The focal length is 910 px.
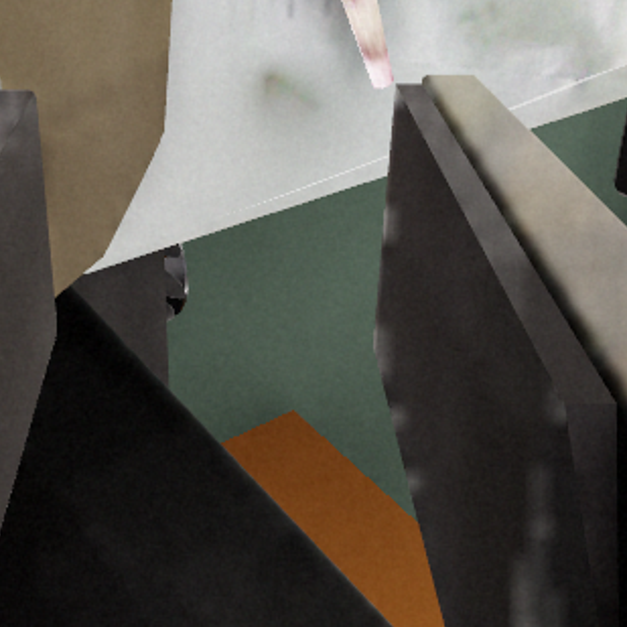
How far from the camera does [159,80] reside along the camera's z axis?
0.584 ft

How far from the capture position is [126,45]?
0.170m

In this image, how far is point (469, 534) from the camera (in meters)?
0.052

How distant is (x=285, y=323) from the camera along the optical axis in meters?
1.394

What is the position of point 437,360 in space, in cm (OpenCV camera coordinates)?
(0.7, 0.3, 5.8)

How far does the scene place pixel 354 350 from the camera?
152.7cm

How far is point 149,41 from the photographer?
172 mm

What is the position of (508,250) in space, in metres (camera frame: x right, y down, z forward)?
(0.010, -0.003, 0.047)

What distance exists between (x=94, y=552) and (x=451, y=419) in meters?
0.272

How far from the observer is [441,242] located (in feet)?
0.183

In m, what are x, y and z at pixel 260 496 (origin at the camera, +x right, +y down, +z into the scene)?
(-0.019, 0.063, 0.334)

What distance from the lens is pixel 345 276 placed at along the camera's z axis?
4.695 feet

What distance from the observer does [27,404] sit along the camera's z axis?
67 millimetres
